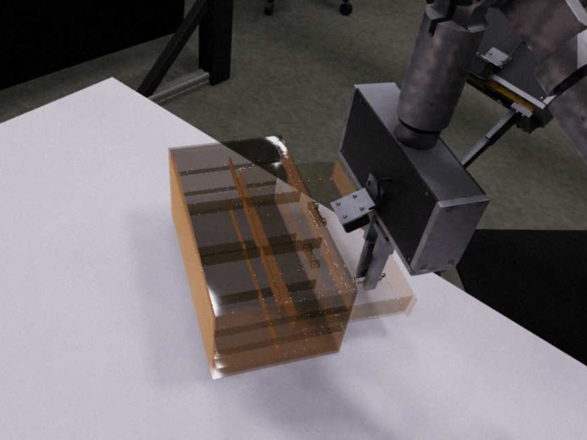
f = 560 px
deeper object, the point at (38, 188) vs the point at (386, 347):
the point at (38, 188)
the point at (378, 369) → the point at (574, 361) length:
22.3 centimeters
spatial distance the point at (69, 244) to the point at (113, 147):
18.1 centimeters
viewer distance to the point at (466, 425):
53.2 centimeters
